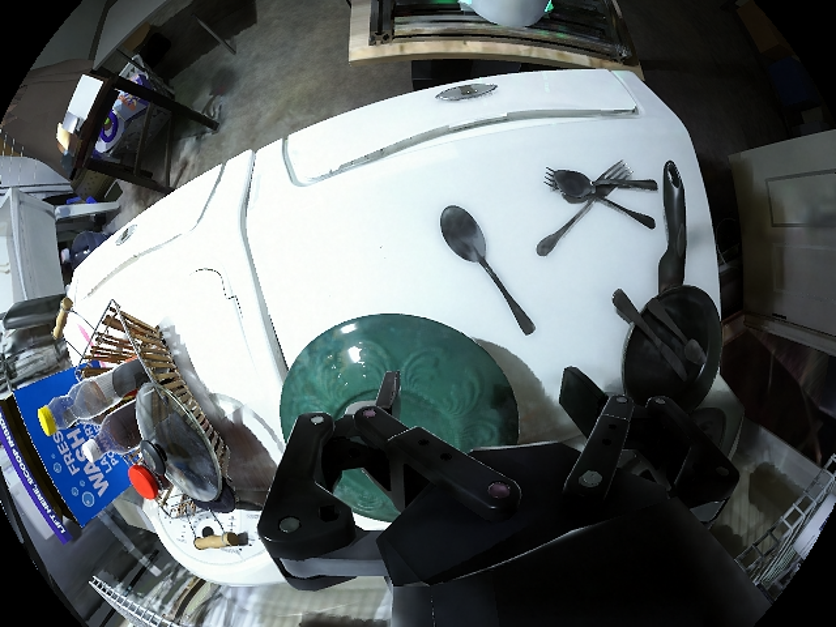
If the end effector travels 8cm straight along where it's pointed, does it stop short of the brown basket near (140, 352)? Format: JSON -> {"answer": true}
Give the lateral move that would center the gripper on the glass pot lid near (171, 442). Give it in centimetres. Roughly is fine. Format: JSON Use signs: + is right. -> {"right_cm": -35}
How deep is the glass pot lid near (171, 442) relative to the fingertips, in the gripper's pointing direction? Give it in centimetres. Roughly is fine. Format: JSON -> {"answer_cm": 8}
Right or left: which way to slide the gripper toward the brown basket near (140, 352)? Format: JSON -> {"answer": "left"}
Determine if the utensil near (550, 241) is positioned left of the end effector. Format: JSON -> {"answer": false}
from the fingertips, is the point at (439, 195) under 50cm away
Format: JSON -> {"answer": true}
